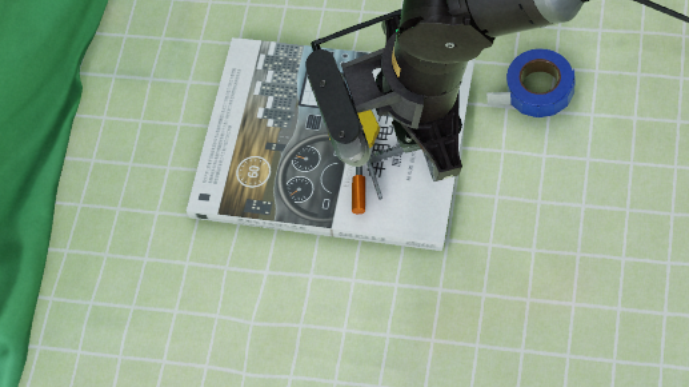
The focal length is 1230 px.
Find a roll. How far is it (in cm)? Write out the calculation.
Position in the image: (536, 108)
Edges: (506, 74), (574, 92)
Span in pixels = sqrt((574 - 506)**2 + (92 - 74)**2) = 70 px
Actual span ~ 6.5 cm
Depth = focal length * actual span / span in pixels = 1230 * 6.5 / 70 = 114.2 cm
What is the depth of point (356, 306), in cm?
108.8
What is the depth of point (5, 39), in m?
1.098
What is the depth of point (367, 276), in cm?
109.9
